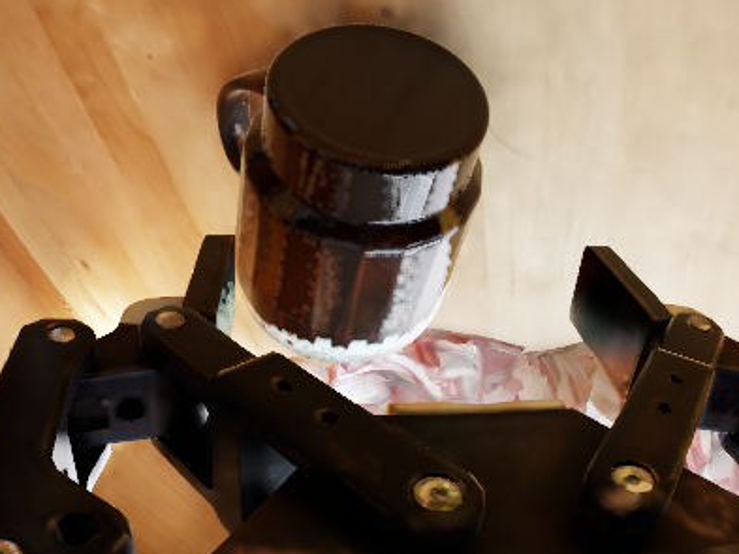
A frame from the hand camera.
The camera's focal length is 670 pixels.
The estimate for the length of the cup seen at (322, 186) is 4.1 inches.
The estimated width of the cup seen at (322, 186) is 2.8 inches.
